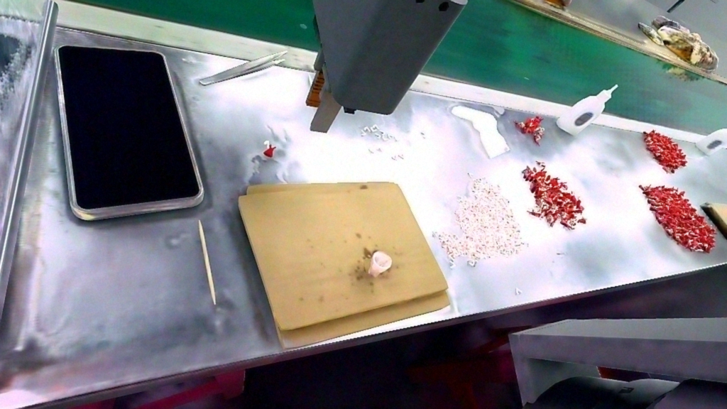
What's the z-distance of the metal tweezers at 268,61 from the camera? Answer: 39.7 cm.
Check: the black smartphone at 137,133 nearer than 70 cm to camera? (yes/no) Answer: Yes.
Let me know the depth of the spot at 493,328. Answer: 134.5 cm.
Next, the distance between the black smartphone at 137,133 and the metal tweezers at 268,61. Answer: 16.7 cm.
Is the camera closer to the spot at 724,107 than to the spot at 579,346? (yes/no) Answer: No.
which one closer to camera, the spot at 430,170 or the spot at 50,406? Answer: The spot at 50,406.
